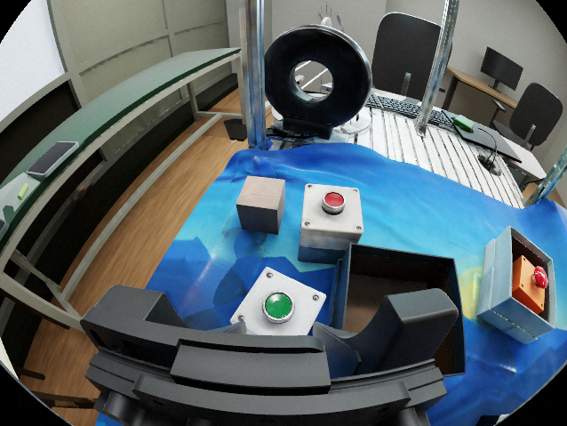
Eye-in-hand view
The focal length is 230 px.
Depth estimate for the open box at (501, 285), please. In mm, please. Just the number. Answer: 212
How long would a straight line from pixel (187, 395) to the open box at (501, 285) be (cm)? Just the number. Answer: 39.1
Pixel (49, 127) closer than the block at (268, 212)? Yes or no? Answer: no
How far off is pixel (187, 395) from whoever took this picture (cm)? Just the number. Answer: 2.6
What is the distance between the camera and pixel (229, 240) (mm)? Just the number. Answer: 336
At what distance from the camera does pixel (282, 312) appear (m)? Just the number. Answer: 0.188
